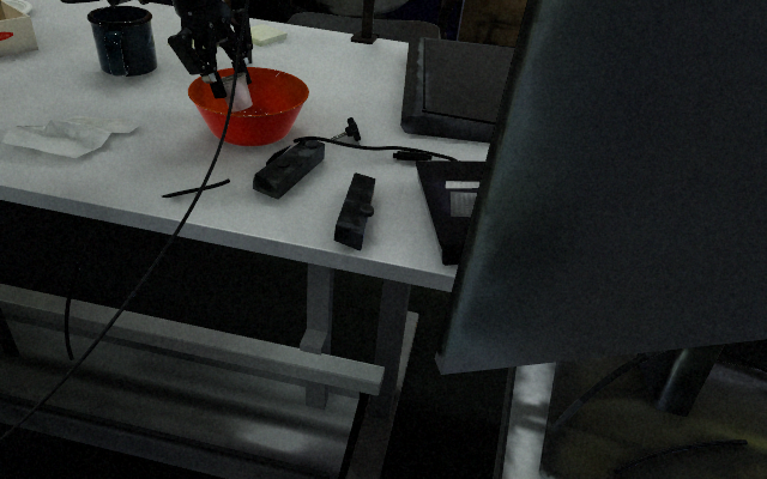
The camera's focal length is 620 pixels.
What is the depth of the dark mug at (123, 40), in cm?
102.2
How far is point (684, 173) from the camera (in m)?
0.310
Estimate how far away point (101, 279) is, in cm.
179.4
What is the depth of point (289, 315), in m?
1.741
